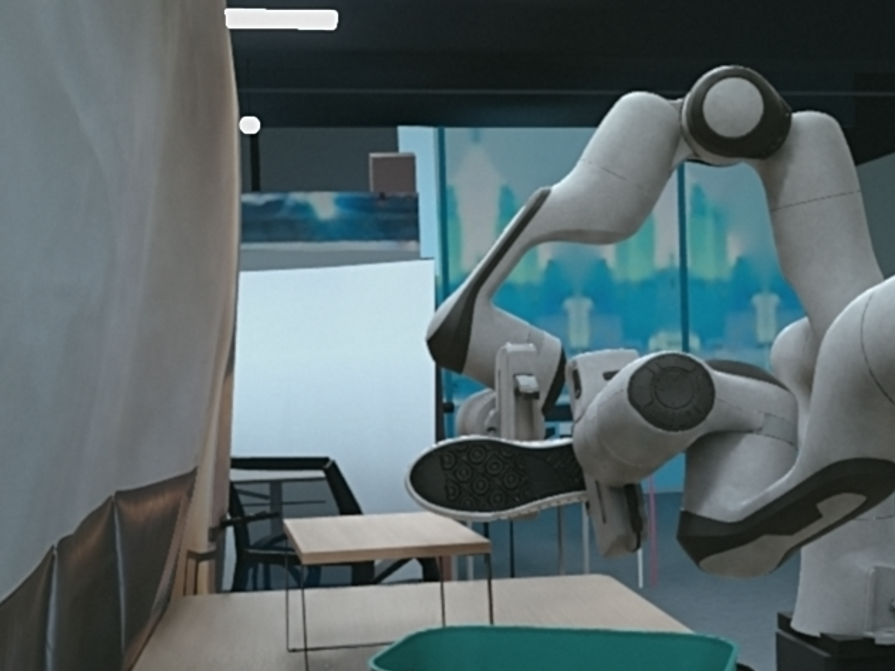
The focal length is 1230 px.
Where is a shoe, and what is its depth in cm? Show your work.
Position in the image: (449, 474)
Endpoints: (496, 438), (496, 518)
Size in pixels = 518 - 438 = 80 px
Real size ≈ 8.2 cm
Depth = focal length · real size / size in pixels = 1230 · 8.2 / 80 = 126.1 cm
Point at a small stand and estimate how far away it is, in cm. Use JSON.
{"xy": [419, 530], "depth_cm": 140.4}
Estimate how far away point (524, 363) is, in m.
1.398
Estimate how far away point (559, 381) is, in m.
1.547
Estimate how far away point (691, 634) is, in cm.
91.5
